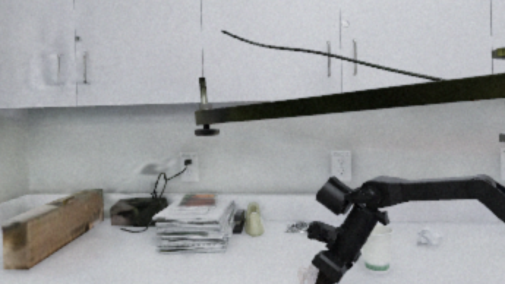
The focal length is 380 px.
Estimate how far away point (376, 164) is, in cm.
144.8
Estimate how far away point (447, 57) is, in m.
1.112
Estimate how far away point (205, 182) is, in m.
1.532
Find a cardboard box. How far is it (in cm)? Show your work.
Pixel: (40, 232)
Endpoints: (42, 204), (61, 248)
Apparent span = √((61 - 42)² + (248 - 204)²) = 48 px
True span ≈ 15.1 cm
Depth = focal length · true span / apparent span = 380 · 15.1 / 48 = 119.5 cm
